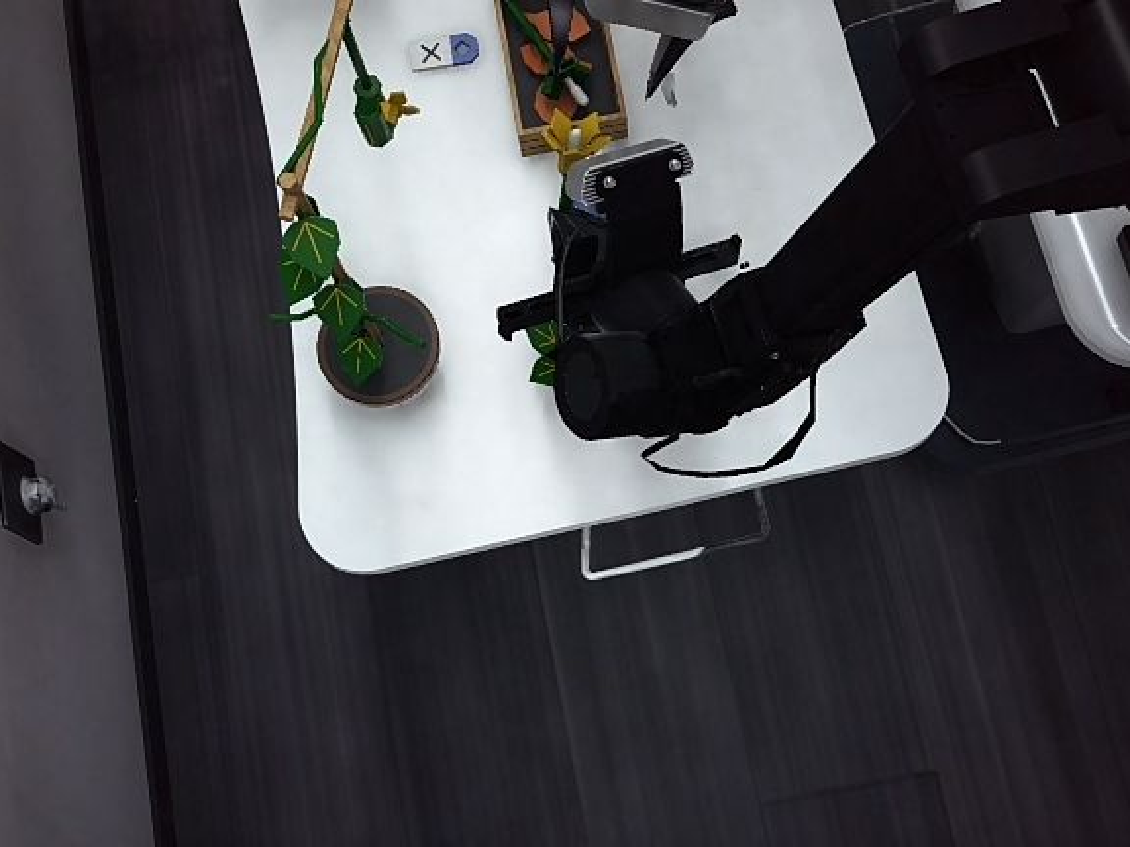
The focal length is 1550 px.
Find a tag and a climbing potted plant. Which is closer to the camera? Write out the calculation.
Tag: pixel (422, 57), depth ≈ 117.7 cm
Climbing potted plant: pixel (367, 332), depth ≈ 103.1 cm
Compare the depths: 103.1 < 117.7
Answer: climbing potted plant
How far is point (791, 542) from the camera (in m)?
1.727
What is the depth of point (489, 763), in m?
1.689
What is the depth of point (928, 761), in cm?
165.3
